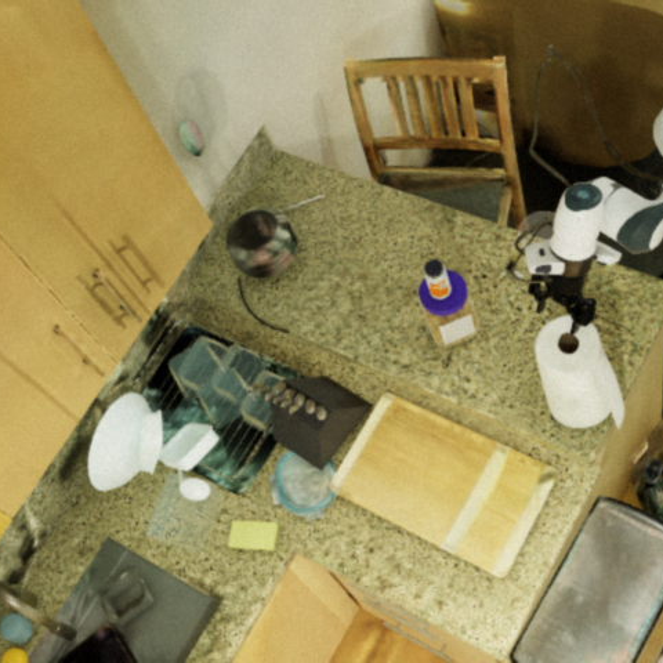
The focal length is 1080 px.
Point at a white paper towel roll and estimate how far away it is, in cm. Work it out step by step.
Location: (591, 394)
Opposite edges: (543, 385), (611, 366)
Apparent size = √((611 − 543)² + (385 − 366)²) = 71 px
Physical size ≈ 15.1 cm
Depth = focal length × physical size ÷ apparent size = 1080 × 15.1 ÷ 71 = 229.7 cm
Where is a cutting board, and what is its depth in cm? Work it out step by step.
Location: (479, 503)
Opposite edges: (357, 436), (531, 525)
Apparent size = √((531 − 357)² + (525 − 436)²) = 195 px
Physical size ≈ 47.7 cm
Depth = focal length × physical size ÷ apparent size = 1080 × 47.7 ÷ 195 = 264.2 cm
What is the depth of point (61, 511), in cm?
284.7
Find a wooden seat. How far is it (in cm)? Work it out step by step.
Location: (431, 183)
Opposite edges: (364, 153), (512, 133)
Apparent size = √((512 − 364)² + (153 − 133)²) = 149 px
Physical size ≈ 46.7 cm
Depth = focal length × physical size ÷ apparent size = 1080 × 46.7 ÷ 149 = 338.5 cm
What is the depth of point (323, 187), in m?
3.001
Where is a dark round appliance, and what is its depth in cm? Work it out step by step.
Location: (267, 245)
Opposite edges: (241, 212), (281, 272)
Apparent size = √((281 − 241)² + (272 − 212)²) = 72 px
Physical size ≈ 19.0 cm
Depth = focal length × physical size ÷ apparent size = 1080 × 19.0 ÷ 72 = 285.0 cm
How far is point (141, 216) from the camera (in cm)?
220.8
